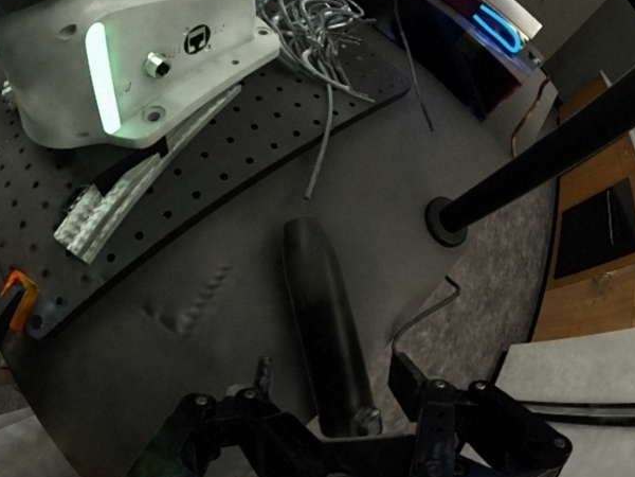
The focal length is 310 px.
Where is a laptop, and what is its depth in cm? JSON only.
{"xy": [490, 1], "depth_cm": 22.7}
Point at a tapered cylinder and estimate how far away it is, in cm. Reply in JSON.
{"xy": [334, 403], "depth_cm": 17.5}
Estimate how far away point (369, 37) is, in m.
0.331
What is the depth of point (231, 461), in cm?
18.8
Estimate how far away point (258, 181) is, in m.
0.242
